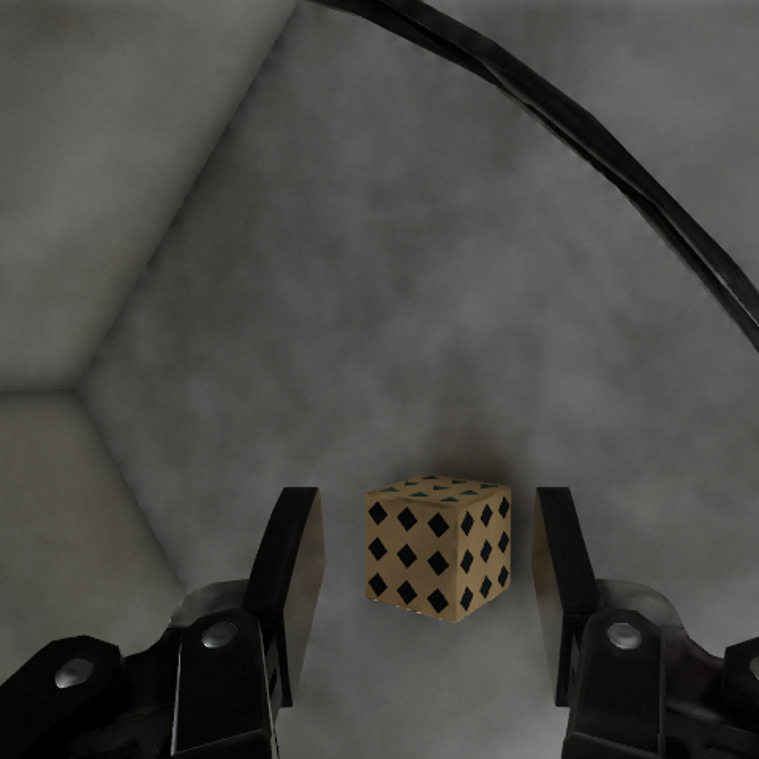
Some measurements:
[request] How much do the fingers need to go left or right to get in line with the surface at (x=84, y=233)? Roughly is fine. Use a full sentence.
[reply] Seen from the wrist camera, the surface at (x=84, y=233) is offset from the fingertips by 12 cm left.
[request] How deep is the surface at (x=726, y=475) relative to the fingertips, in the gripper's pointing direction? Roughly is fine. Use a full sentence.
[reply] Projected onto the approach axis, the distance from the fingertips to the surface at (x=726, y=475) comes to 1 cm.
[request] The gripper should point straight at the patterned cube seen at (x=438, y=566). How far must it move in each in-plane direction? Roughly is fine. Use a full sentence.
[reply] Relative to where the gripper currently aims, the patterned cube seen at (x=438, y=566) lies 0 cm right and 2 cm down.
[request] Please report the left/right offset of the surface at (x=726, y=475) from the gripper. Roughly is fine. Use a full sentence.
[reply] The left/right gap between the gripper fingers and the surface at (x=726, y=475) measures 7 cm right.
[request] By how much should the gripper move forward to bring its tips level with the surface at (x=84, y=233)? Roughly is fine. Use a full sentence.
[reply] The approach-axis offset between the TCP and the surface at (x=84, y=233) is 12 cm.
